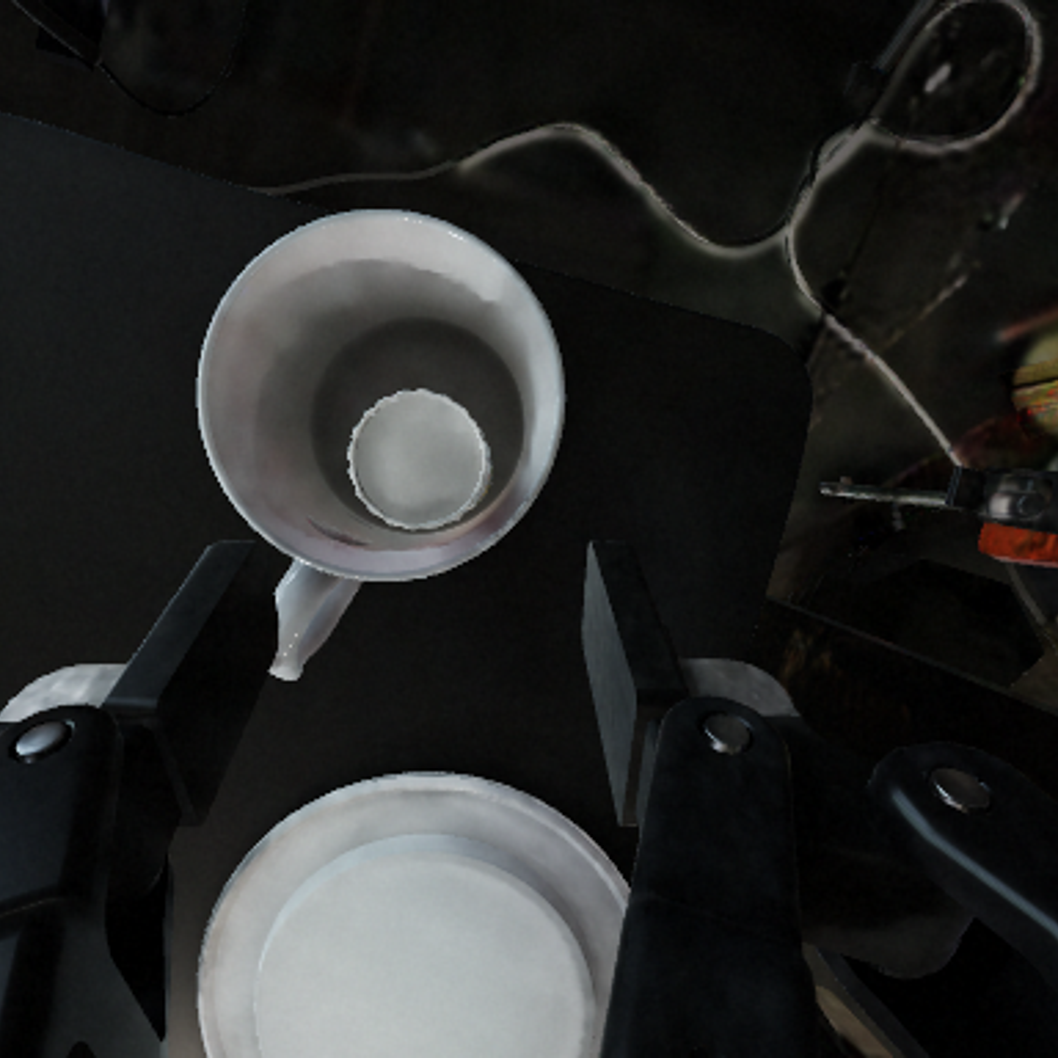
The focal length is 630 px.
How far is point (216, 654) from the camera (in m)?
0.084
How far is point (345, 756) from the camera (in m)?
0.267
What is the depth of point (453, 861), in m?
0.255
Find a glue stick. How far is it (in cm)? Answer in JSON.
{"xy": [395, 469], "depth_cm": 13.6}
